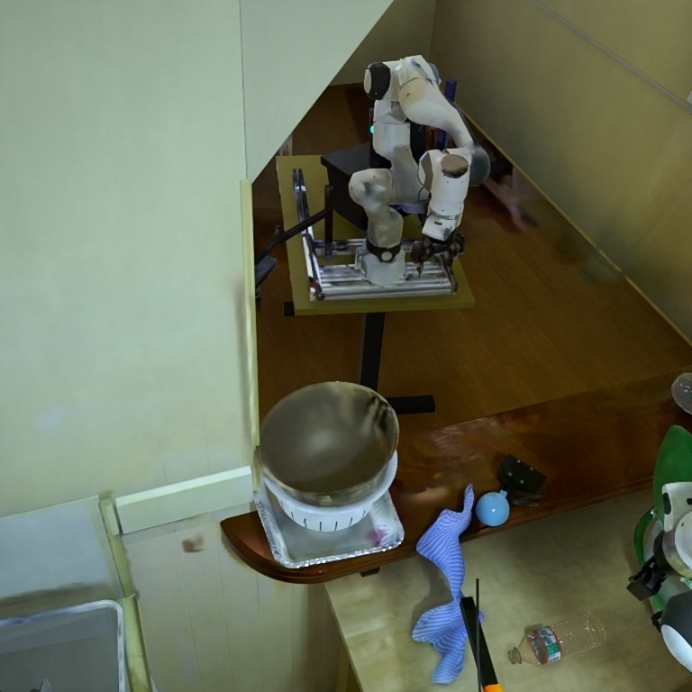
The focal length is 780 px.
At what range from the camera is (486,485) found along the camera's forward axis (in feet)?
5.389

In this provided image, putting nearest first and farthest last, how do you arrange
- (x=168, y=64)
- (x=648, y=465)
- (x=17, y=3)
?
(x=17, y=3)
(x=168, y=64)
(x=648, y=465)

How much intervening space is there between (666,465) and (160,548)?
983 mm

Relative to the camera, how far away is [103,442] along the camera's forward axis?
4.237 ft

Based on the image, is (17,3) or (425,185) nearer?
(17,3)

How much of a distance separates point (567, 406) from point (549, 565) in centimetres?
36.9

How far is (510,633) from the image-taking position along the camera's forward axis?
1564 mm

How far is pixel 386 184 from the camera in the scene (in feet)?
7.785

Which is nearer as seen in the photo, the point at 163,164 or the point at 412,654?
the point at 163,164

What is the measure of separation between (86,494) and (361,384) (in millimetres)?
1759

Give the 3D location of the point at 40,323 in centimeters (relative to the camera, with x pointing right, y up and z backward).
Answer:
(-43.0, 3.1, -109.3)

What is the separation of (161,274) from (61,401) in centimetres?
27.4

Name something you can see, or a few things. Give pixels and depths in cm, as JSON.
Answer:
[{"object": "metal bowl", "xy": [341, 424], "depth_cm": 155.8}, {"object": "clear plastic bottle", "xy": [550, 646], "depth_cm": 148.9}, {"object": "blue striped cloth", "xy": [440, 629], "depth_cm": 150.7}]

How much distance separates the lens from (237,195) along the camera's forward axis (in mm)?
1065

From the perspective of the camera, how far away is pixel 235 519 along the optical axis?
154.8 cm

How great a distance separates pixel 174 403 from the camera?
128.7 centimetres

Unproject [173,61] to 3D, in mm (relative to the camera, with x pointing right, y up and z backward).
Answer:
(-203, 335, -915)

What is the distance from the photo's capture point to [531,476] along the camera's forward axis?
1603 millimetres
